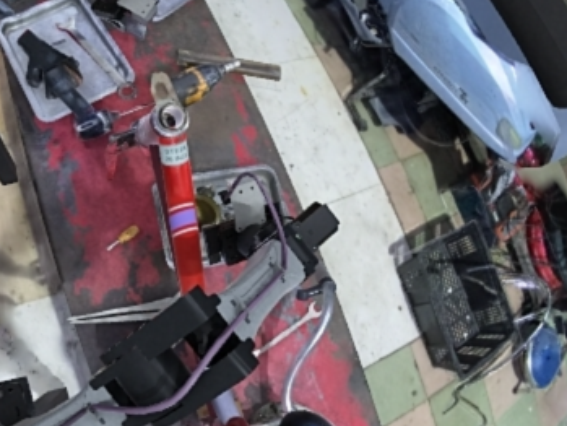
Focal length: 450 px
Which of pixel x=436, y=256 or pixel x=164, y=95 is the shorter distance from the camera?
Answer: pixel x=164, y=95
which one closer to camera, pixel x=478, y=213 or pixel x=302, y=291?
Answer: pixel x=302, y=291
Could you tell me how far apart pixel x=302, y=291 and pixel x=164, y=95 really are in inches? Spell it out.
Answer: twenty inches
